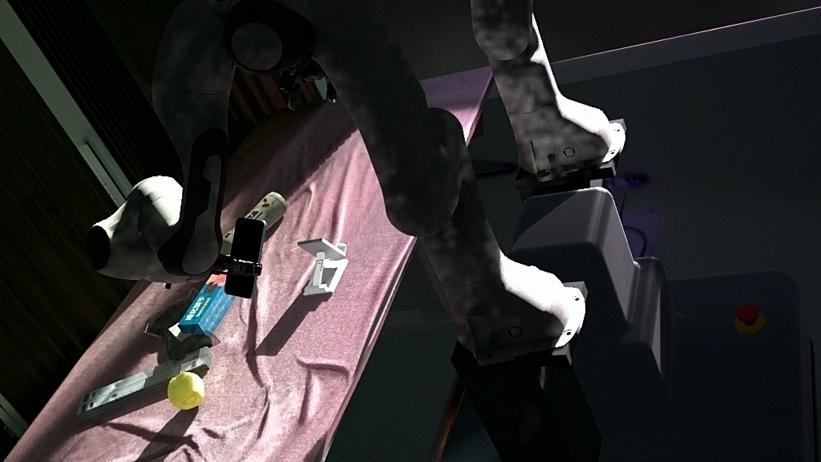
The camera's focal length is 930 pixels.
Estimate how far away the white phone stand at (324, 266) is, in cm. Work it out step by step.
Real span ≈ 11.4 cm
Edges: (321, 238), (327, 294)
Span in pixels = √((327 − 321)² + (294 − 238)²) = 56 px
Depth = focal length × real span ÷ span in pixels = 930 × 11.4 ÷ 56 = 189.3 cm
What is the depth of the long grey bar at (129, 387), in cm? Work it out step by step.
Real span ≈ 29.7 cm
Edges: (77, 409), (210, 356)
Span in pixels = √((210 − 77)² + (409 − 356)²) = 143 px
Depth = focal length × real span ÷ span in pixels = 930 × 29.7 ÷ 143 = 193.2 cm
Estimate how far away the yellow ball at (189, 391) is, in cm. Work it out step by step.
Real span ≈ 6.7 cm
Edges: (167, 391), (204, 391)
Span in pixels = 204 − 167 = 37 px
Depth = focal length × real span ÷ span in pixels = 930 × 6.7 ÷ 37 = 168.4 cm
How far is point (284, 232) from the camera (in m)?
2.166
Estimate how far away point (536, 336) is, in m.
1.510
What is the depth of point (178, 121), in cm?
132.8
